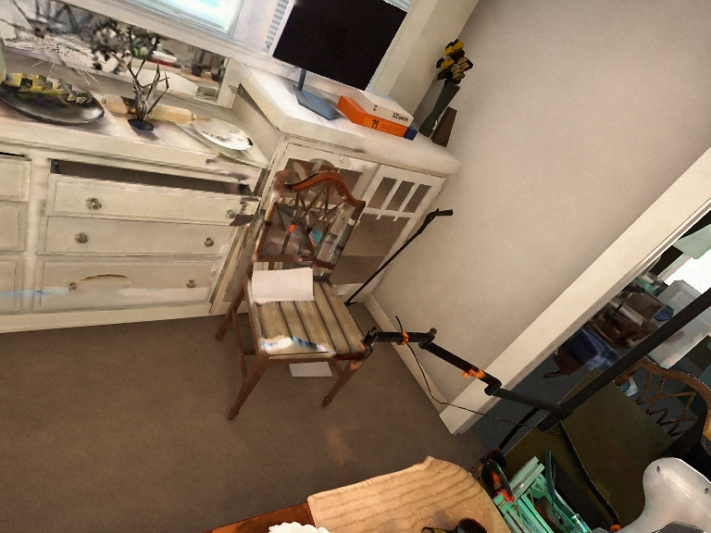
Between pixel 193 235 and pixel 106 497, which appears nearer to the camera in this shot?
pixel 106 497

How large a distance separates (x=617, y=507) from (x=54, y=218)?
197.6 cm

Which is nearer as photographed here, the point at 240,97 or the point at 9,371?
the point at 9,371

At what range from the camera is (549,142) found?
186.3cm

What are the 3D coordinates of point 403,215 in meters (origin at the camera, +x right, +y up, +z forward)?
(0.260, 0.281, 2.294)

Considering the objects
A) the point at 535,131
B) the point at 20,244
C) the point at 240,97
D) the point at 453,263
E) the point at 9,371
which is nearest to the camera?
the point at 20,244

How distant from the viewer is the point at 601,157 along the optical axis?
1.705 m

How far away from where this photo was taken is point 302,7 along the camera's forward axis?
1.570m

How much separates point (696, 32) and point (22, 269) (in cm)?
248.1

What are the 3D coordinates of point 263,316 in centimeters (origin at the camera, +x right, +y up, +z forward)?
(-34.6, -18.6, 157.6)

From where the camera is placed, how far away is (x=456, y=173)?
2229mm

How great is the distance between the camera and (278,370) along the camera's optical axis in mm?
2008

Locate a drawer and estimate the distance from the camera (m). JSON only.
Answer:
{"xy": [57, 279], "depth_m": 1.512}

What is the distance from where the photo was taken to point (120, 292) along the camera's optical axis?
66.86 inches

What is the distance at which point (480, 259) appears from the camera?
212.2 cm

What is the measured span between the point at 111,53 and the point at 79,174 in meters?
0.461

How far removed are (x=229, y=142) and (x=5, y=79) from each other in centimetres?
64.9

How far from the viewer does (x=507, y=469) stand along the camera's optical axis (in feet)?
3.927

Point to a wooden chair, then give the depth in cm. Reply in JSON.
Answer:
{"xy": [324, 323], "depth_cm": 171.2}
